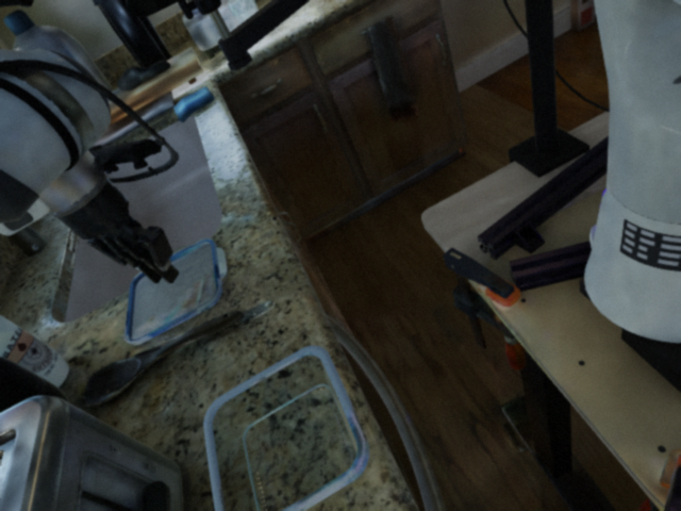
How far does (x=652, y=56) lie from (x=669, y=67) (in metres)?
0.012

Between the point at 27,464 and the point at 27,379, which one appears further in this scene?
the point at 27,379

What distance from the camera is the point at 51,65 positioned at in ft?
1.230

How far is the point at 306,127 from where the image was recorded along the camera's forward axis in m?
1.715

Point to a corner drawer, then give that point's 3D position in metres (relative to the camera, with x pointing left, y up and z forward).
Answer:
(275,80), at (0.231, 0.619, 1.554)

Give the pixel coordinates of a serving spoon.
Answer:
(94, 395)

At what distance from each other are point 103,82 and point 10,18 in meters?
0.326

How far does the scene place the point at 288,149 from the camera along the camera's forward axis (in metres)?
1.743

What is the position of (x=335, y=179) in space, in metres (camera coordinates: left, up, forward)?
(0.021, 0.328, 1.899)

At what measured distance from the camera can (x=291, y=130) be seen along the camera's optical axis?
1700 millimetres

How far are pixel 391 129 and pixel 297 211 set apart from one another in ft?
1.729

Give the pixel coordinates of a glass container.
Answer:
(303, 446)

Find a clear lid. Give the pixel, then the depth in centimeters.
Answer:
(188,290), 73.2 centimeters

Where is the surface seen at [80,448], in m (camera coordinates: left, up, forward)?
(0.220, -0.163, 0.372)

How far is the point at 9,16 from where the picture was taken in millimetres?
1511

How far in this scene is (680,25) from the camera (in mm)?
273

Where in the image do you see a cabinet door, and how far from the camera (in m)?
(382, 165), 1.942 m

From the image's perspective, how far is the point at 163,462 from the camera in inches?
18.42

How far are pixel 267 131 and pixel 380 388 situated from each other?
50.25 inches

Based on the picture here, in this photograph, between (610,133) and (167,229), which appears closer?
(610,133)

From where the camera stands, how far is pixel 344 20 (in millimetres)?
1526

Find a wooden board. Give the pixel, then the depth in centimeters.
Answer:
(183, 63), 150.8 centimeters

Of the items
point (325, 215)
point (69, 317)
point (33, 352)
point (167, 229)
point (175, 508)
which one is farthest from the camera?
point (325, 215)
